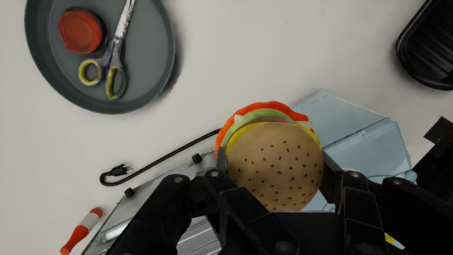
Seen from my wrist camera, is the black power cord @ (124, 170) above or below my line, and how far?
Down 15.9 cm.

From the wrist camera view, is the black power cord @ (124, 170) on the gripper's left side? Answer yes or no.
Yes.

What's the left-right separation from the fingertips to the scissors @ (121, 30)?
Left 21.2 cm.

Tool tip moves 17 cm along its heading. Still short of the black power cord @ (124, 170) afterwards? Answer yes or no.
Yes.

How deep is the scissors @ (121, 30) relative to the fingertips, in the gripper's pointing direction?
Around 27.4 cm.

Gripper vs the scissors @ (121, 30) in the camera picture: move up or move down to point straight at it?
Up.

